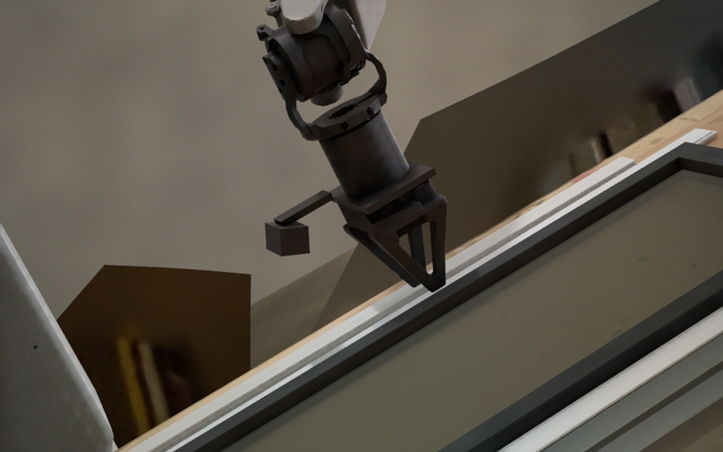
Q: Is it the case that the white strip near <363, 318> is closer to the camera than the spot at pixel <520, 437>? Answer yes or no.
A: No.
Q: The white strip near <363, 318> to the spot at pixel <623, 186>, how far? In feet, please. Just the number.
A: 0.8
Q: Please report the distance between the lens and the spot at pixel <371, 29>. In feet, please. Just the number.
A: 4.6
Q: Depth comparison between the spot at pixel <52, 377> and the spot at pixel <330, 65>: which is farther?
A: spot at pixel <52, 377>
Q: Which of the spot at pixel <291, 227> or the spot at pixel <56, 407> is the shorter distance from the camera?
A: spot at pixel <291, 227>
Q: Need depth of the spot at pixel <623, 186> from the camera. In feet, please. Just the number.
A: 4.6
